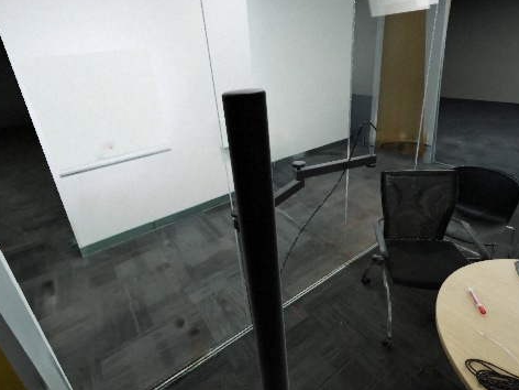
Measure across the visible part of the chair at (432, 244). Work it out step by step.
Physical span ≈ 70.2 cm
Opposite edges: (368, 265), (474, 231)
Apparent span = √((474 - 368)² + (265 - 231)²) = 111 px
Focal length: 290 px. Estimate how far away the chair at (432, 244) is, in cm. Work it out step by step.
Distance from the camera = focal length · physical span / apparent span = 290 · 70.2 / 111 = 183.4 cm
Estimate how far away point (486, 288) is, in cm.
121.1
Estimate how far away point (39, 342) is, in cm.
114.2
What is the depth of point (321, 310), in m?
2.057
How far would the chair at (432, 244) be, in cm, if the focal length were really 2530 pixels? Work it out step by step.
Distance from the camera = focal length · physical span / apparent span = 2530 · 70.2 / 111 = 1600.1 cm
